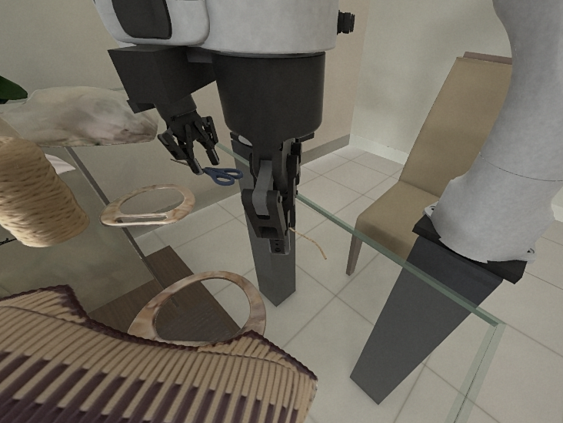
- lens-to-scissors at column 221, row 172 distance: 601 millimetres.
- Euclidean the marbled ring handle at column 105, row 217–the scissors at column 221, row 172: 240 millimetres.
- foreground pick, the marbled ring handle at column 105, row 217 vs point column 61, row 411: Point column 61, row 411.
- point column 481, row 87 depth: 889 millimetres.
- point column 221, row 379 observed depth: 175 millimetres.
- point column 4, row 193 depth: 380 millimetres.
